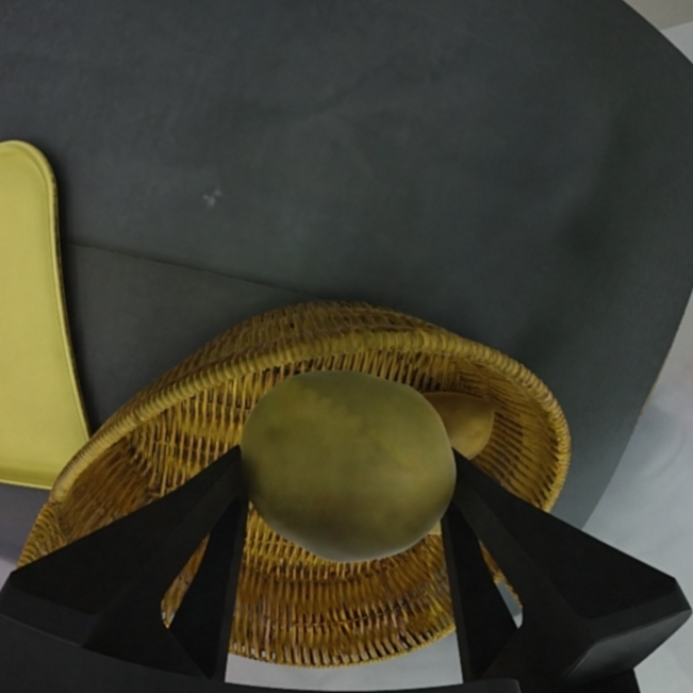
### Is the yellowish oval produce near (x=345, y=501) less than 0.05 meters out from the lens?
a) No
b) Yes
a

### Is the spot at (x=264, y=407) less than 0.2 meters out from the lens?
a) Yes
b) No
a

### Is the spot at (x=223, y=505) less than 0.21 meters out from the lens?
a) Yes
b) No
a

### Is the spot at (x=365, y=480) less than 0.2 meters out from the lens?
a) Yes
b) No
a

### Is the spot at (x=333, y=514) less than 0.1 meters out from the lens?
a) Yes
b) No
a

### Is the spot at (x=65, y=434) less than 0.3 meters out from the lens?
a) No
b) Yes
b

